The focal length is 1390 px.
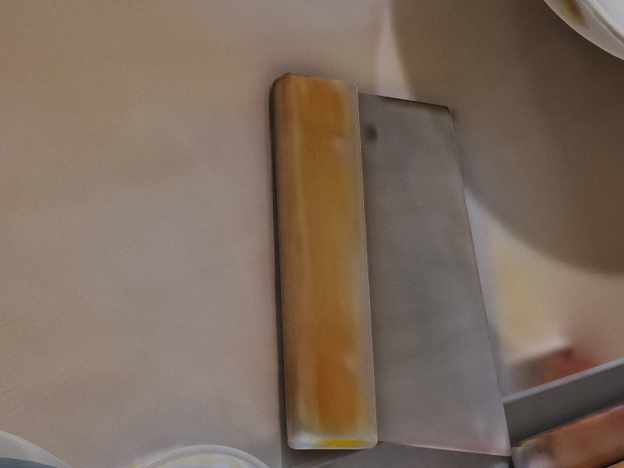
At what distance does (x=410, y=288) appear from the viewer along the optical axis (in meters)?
0.574

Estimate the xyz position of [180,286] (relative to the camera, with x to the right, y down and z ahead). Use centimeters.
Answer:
(-5.0, 2.0, 52.4)

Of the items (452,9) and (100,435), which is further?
(452,9)

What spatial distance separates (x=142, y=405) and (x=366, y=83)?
0.175m

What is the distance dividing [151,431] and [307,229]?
0.100 metres

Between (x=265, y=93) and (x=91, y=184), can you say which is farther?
(x=265, y=93)

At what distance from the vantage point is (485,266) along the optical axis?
0.607 metres

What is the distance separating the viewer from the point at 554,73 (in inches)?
25.67

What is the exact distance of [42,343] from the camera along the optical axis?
1.607 feet

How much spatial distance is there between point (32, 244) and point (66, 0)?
96 mm

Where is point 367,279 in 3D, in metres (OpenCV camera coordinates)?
(0.022, 0.018, 0.554)

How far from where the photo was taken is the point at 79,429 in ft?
1.611

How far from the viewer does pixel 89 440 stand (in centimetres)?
49.2

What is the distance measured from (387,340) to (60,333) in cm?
13.8

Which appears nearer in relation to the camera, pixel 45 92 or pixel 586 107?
pixel 45 92

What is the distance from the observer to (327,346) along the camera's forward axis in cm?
53.6

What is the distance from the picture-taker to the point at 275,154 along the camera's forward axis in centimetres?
55.6
